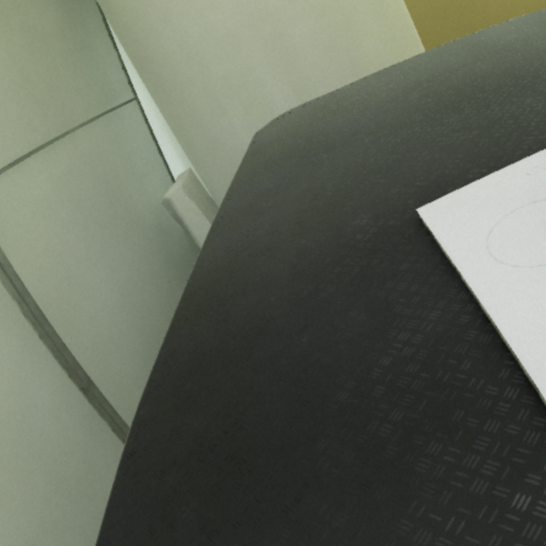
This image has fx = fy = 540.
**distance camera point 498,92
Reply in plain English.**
Maybe 46.8 cm.

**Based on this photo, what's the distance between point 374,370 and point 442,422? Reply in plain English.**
Estimated: 5.2 cm.

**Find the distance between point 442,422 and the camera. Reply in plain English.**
It's about 19.5 cm away.

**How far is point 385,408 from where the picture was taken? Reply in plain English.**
Close to 21.9 cm.

